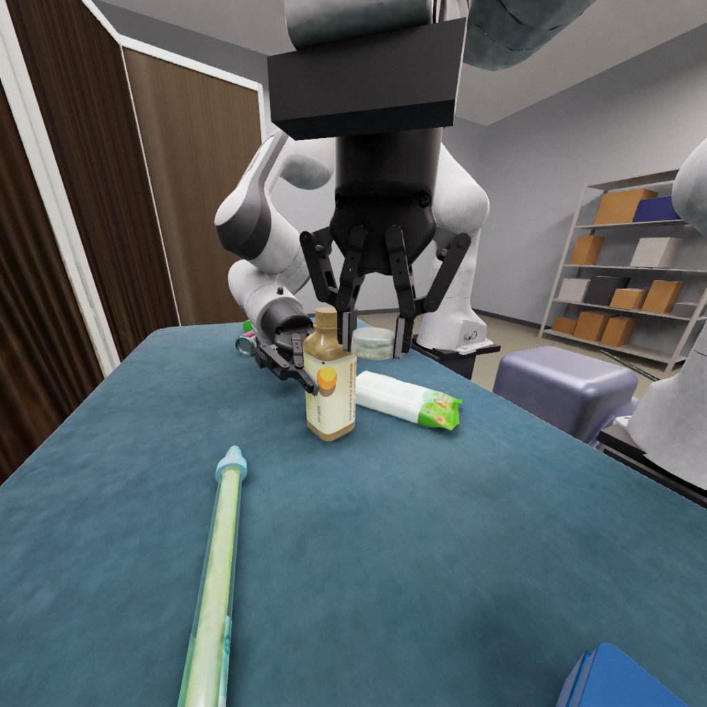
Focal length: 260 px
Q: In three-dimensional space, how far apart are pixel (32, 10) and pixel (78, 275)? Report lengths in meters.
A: 0.662 m
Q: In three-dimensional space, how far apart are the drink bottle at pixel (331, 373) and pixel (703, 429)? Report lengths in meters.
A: 0.432 m
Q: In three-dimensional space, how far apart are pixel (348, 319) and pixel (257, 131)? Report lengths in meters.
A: 1.639 m
